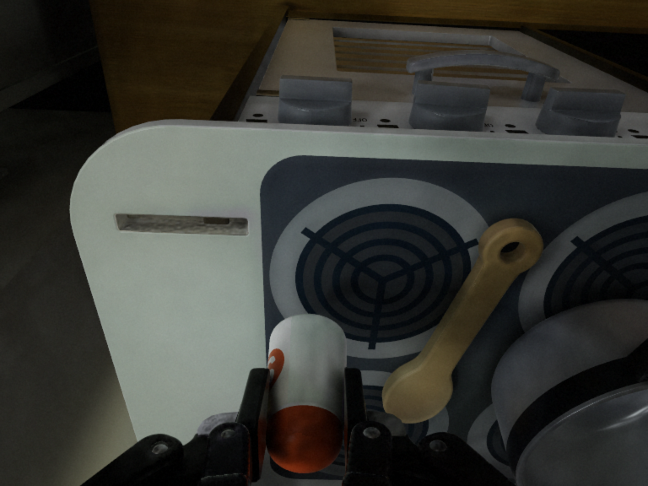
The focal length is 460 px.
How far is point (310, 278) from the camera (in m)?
0.237
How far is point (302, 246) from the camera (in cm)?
22.6
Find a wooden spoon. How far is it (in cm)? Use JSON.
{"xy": [414, 384], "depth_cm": 26.8}
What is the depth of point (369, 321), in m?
0.255
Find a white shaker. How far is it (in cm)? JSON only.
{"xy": [309, 430], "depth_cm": 15.5}
